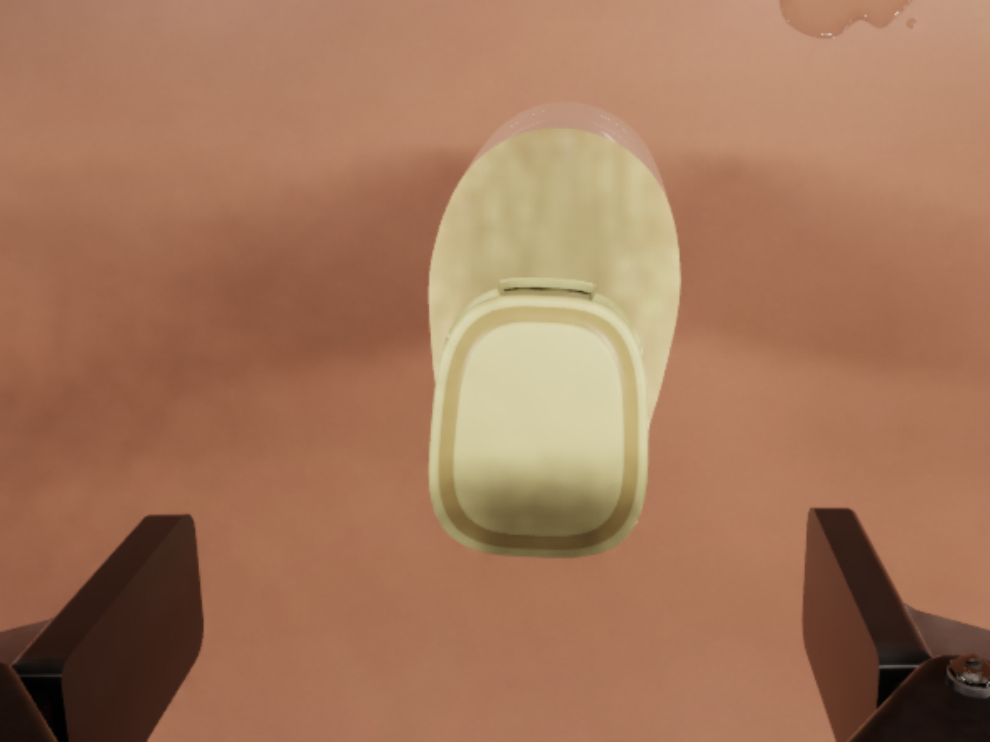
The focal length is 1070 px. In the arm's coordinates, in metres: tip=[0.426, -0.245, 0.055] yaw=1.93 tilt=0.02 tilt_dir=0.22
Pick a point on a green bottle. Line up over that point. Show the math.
Green bottle: at (573, 246)
Going straight down, the gripper lands at: (522, 451)
Gap right in the picture ≈ 0.008 m
Gap up in the picture ≈ 0.030 m
Picture right, in the arm's axes = (cos(yaw), sin(yaw)) = (cos(1.93), sin(1.93)) = (-0.352, 0.936)
Picture up, in the arm's axes = (-sin(yaw), cos(yaw)) = (-0.936, -0.352)
Move = gap right * picture right + gap up * picture up = 0.008 * (-0.352, 0.936) + 0.030 * (-0.936, -0.352) = (-0.031, -0.003) m
Target = tip + move = (0.426, -0.245) + (-0.031, -0.003) = (0.395, -0.248) m
Distance to move = sqrt((-0.031)^2 + (-0.003)^2) = 0.031 m
Lined up before the move (within 0.02 m)? 0.031 >= 0.02, so no
